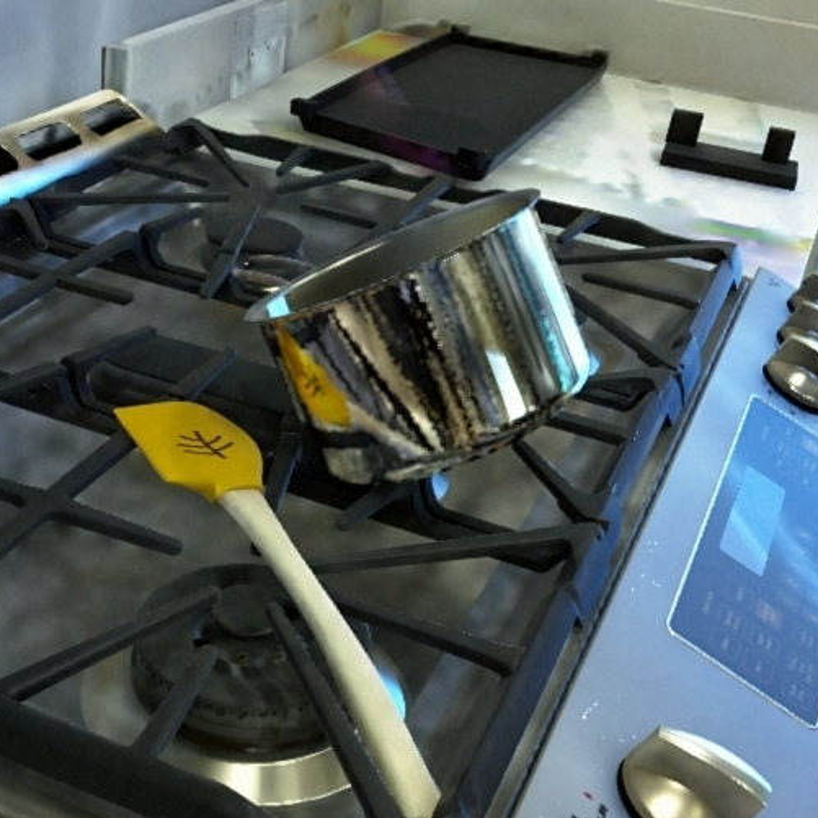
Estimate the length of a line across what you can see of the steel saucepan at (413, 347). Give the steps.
Real size ≈ 15.4 cm
Opposite edges: (282, 381), (572, 307)
Size in the image = √((572 − 282)² + (381 − 307)²) = 299 px
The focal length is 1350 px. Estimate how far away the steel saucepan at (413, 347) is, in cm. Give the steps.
Distance = focal length × real size / size in the image = 1350 × 15.4 / 299 = 69.5 cm
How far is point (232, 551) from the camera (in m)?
0.782
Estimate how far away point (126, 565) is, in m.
0.760
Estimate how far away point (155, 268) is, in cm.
100.4
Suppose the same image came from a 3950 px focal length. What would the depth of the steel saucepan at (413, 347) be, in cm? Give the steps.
Distance = focal length × real size / size in the image = 3950 × 15.4 / 299 = 203.4 cm
